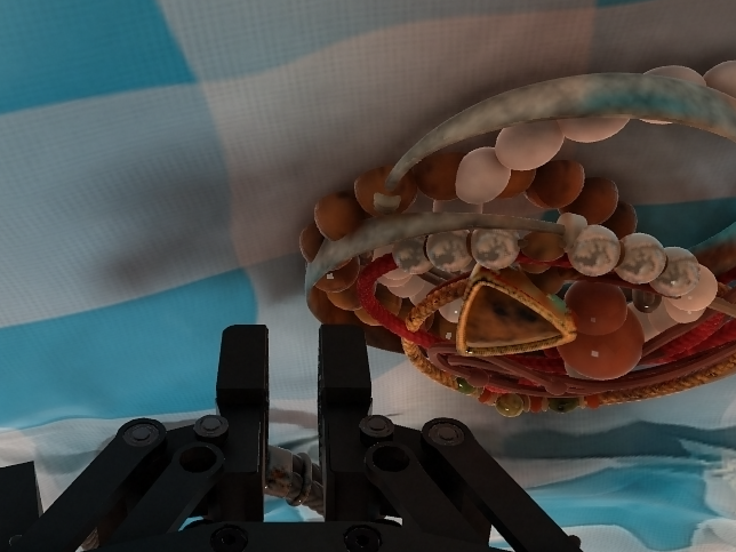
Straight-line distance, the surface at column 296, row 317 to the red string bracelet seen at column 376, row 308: 2.5 cm.
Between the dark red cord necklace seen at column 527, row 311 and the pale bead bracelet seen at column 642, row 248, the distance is 2.1 cm.
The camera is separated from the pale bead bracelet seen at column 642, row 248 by 13.4 cm.
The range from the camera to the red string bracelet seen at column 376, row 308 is 16.2 cm.
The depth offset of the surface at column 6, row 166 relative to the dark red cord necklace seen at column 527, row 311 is -3.2 cm.
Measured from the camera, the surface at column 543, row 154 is 12.9 cm away.
